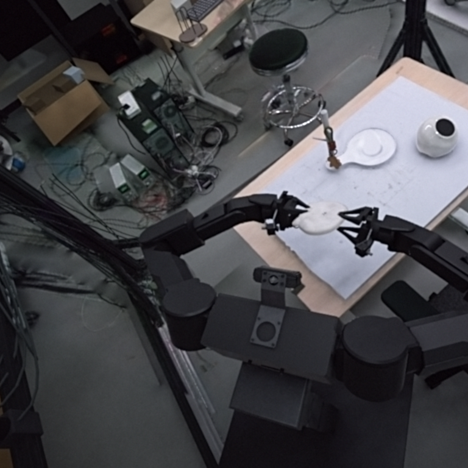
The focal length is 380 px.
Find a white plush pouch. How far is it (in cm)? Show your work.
Pixel: (328, 216)
Opposite edges: (296, 218), (342, 218)
Apparent size = 342 − 296 = 46 px
True size ≈ 12.8 cm
Distance = focal length × true size ÷ apparent size = 380 × 12.8 ÷ 46 = 105.7 cm
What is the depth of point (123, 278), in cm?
189.2
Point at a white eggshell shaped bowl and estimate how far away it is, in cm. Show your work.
Pixel: (439, 134)
Opposite edges: (429, 155), (445, 116)
Apparent size = √((445 − 429)² + (155 − 116)²) = 42 px
True size ≈ 13.1 cm
Distance = focal length × true size ÷ apparent size = 380 × 13.1 ÷ 42 = 118.5 cm
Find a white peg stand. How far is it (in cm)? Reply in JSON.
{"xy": [368, 142], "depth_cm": 134.8}
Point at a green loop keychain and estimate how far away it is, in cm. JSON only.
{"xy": [331, 146], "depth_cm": 123.7}
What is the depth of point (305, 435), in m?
1.313
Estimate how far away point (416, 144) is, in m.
1.291
